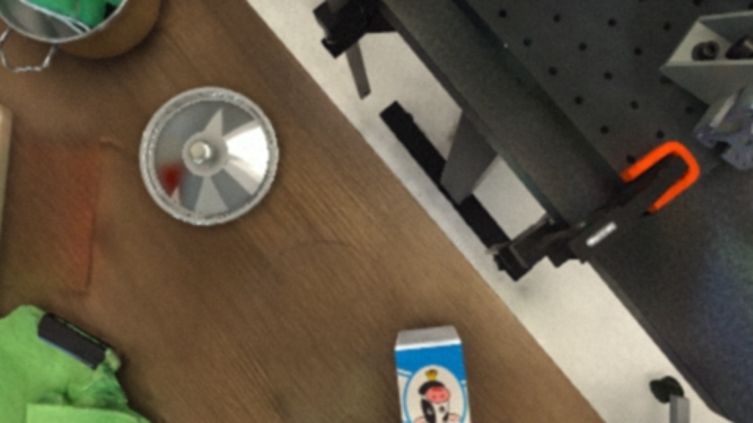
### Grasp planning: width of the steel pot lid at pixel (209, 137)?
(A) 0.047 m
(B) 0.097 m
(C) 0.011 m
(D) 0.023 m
(B) 0.097 m

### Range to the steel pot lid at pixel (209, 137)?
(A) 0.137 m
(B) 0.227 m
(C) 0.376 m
(B) 0.227 m

